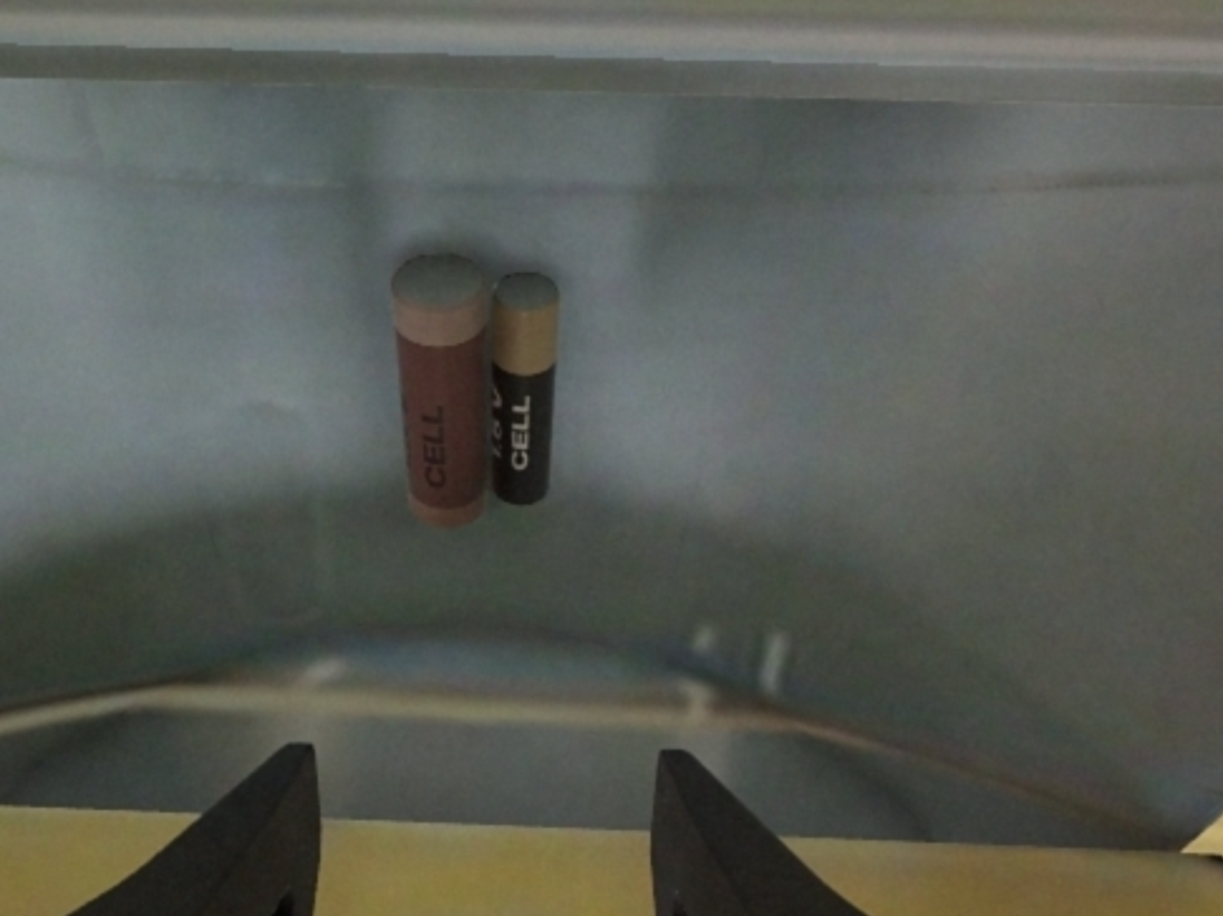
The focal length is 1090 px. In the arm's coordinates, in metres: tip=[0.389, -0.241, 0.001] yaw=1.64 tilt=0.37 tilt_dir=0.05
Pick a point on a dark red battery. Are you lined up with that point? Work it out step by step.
Dark red battery: pixel (457, 417)
Where the gripper would land: (498, 343)
Offset right in the image ≈ -0.006 m
Offset up in the image ≈ -0.012 m
Image right, in the arm's axes = (cos(yaw), sin(yaw)) = (cos(1.64), sin(1.64)) = (-0.069, 0.998)
Image up, in the arm's axes = (-sin(yaw), cos(yaw)) = (-0.998, -0.069)
Move = offset right · image right + offset up · image up = -0.006 · (-0.069, 0.998) + (-0.012) · (-0.998, -0.069) = (0.012, -0.005) m
New position = tip + move = (0.389, -0.241) + (0.012, -0.005) = (0.401, -0.246) m
Distance to move = √(0.012² + (-0.005)²) = 0.013 m
Lined up (within 0.02 m)? 0.013 < 0.02, so yes
